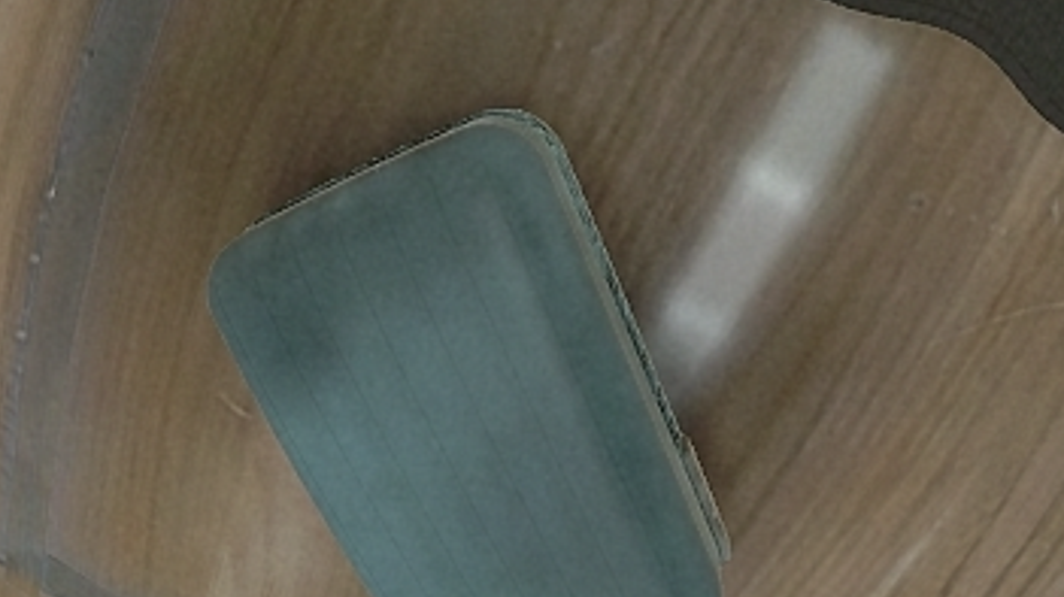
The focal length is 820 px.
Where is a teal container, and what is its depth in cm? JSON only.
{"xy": [428, 404], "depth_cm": 14.5}
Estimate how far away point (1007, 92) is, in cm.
17.2
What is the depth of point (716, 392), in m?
0.198
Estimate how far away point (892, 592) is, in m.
0.220
